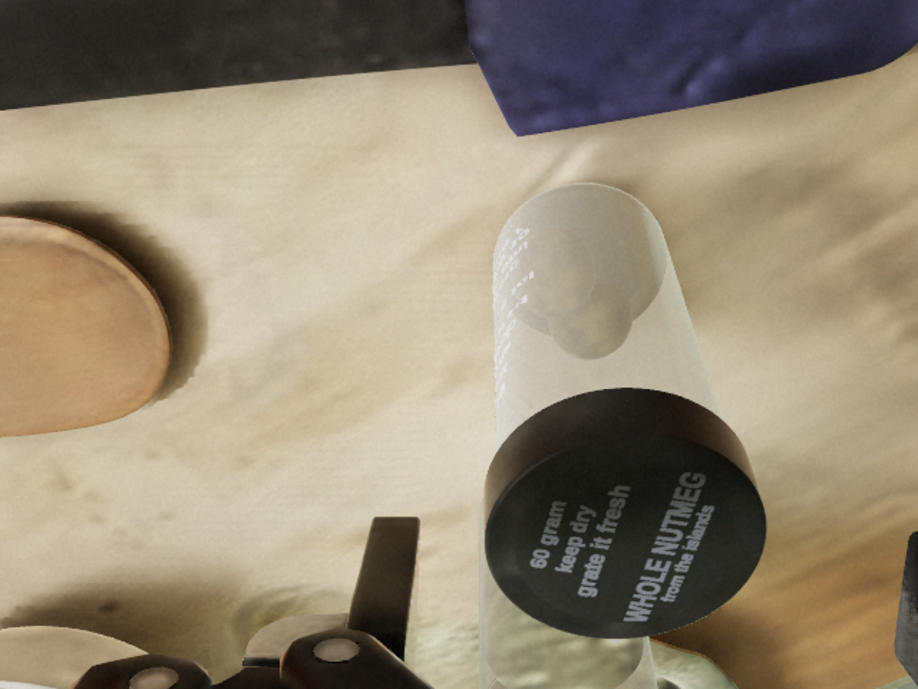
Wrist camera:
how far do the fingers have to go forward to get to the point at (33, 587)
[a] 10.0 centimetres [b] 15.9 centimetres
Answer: b
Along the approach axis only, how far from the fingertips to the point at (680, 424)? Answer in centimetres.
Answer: 1.0 centimetres.
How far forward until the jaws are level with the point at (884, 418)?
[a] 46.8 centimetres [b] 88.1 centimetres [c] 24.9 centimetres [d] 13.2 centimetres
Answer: d
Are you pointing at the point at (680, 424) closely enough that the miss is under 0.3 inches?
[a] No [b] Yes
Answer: a
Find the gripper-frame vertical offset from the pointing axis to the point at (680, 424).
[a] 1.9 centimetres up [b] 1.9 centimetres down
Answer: a
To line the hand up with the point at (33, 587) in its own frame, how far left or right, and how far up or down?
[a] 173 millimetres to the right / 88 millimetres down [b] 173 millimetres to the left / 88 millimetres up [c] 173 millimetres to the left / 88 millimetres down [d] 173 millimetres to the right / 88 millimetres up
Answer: c
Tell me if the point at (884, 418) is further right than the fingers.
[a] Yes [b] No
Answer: a
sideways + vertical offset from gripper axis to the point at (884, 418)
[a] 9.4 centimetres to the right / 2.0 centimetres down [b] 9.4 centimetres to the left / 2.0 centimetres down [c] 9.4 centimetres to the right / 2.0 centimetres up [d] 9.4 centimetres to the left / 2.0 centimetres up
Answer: a
